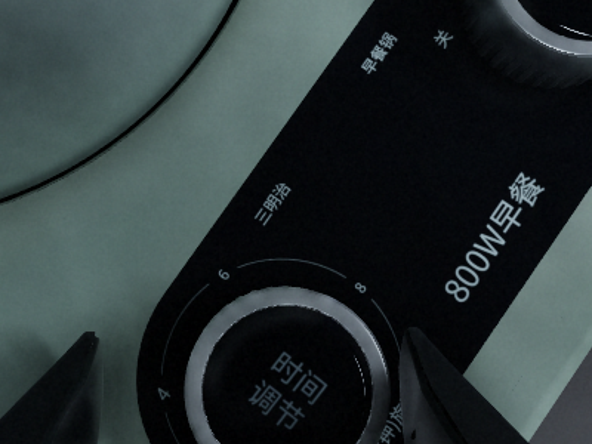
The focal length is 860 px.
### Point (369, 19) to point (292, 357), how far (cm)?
It's about 6.6 cm.

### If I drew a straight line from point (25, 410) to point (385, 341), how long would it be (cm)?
~6.5 cm

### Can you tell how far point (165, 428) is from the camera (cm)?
Around 15.1 cm.

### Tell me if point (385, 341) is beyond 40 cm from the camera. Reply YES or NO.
NO

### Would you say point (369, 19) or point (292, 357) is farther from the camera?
That's point (369, 19).

